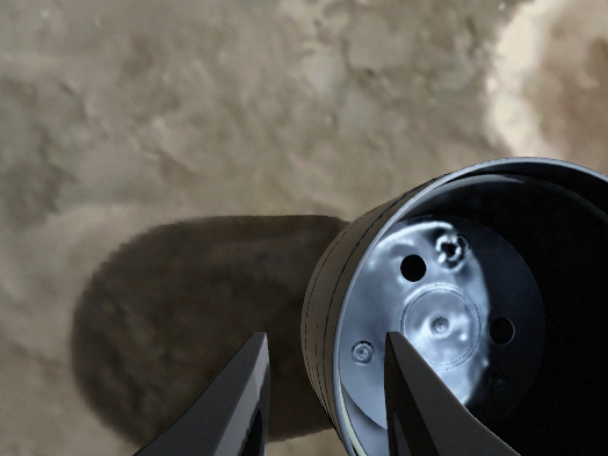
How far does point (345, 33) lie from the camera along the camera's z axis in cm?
36.1

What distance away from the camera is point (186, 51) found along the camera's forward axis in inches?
13.91

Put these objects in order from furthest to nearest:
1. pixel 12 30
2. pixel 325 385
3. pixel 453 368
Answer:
pixel 12 30 > pixel 453 368 > pixel 325 385

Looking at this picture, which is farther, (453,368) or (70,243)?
(70,243)

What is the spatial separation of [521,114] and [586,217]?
0.184 metres

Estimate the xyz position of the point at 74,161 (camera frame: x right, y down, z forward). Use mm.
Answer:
(-152, -44, 347)

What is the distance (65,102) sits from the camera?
0.347 metres

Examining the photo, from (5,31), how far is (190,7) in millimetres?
123

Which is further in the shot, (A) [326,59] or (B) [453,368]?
(A) [326,59]

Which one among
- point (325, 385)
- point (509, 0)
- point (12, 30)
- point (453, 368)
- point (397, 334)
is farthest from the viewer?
point (509, 0)

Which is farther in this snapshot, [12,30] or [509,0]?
[509,0]

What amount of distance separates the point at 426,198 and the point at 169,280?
213mm

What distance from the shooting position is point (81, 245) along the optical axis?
347 millimetres

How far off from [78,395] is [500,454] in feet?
1.120

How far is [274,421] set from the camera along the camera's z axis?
353 millimetres

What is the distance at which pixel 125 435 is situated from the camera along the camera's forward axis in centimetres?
34.6

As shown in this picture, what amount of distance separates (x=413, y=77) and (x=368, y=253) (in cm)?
23.2

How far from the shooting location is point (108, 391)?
0.346 metres

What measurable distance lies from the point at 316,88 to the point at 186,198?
0.386 ft

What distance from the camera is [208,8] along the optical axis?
0.355 meters

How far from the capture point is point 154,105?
35.1 cm

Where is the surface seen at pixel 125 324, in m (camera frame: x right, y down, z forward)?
(-0.118, 0.064, 0.348)

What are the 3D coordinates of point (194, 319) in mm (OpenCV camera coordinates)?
(-74, 62, 351)
